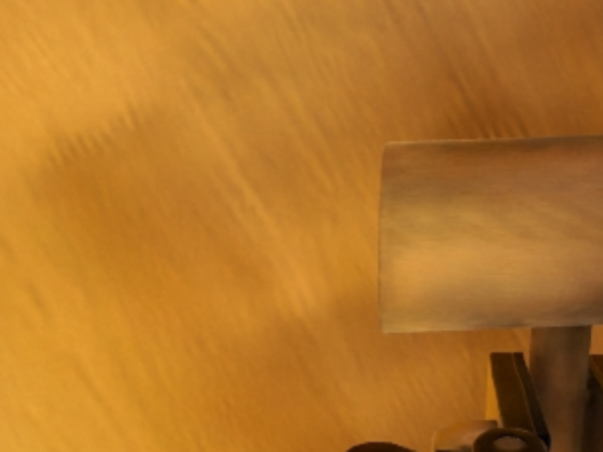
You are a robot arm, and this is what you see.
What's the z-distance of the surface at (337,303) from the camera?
In this image, the depth of the surface at (337,303) is roughly 23.6 cm.
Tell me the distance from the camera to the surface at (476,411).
The scene depth at the surface at (476,411) is 23.8 cm.
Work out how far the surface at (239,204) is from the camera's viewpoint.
The surface at (239,204) sits 23.4 cm from the camera.
